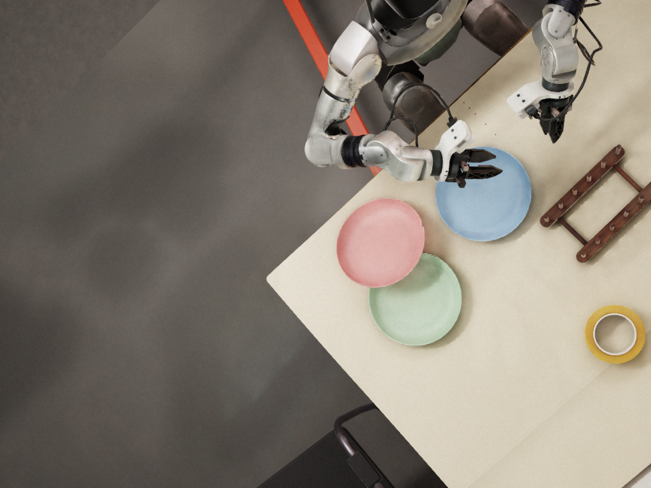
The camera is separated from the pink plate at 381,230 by 2.10 metres.
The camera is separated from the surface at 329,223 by 2.14 metres.
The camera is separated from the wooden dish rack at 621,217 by 1.98 metres.
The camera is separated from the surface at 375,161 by 1.86 metres.
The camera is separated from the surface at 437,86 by 2.89 metres.
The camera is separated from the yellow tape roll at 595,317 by 1.96 metres.
